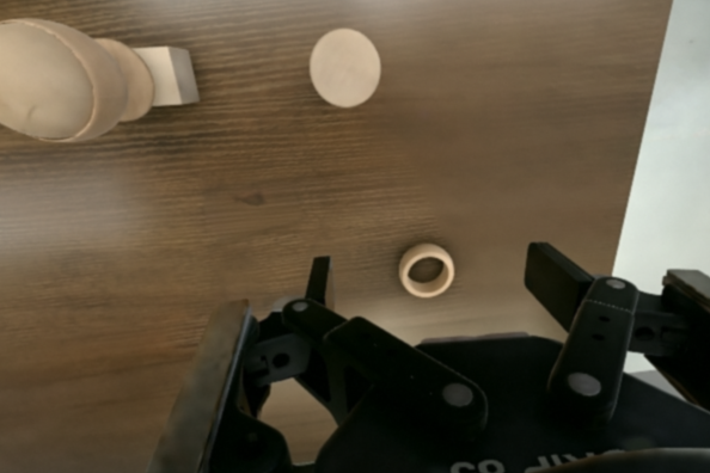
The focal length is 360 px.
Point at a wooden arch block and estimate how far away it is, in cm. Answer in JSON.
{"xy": [181, 78], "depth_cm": 20.7}
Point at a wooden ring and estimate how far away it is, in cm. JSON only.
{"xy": [446, 281], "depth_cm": 28.2}
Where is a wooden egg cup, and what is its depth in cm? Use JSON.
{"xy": [130, 80], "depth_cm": 19.3}
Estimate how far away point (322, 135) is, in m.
0.246
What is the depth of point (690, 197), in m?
1.056
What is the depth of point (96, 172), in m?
0.248
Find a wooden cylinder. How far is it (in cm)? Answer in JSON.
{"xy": [352, 61], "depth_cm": 14.8}
